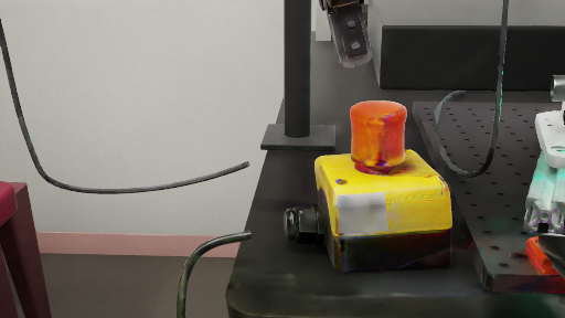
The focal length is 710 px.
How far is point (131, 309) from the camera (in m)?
2.051
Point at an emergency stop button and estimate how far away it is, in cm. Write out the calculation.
Position in the image: (383, 223)
Opposite edges: (360, 101), (370, 270)
Span in pixels = sqrt((370 - 360)^2 + (270 - 101)^2) = 169 px
Physical span: about 11.0 cm
Distance from the camera = focal length * physical span / span in pixels = 710 * 11.0 / 169 = 46.2 cm
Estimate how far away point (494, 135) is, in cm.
52.0
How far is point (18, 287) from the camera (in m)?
1.481
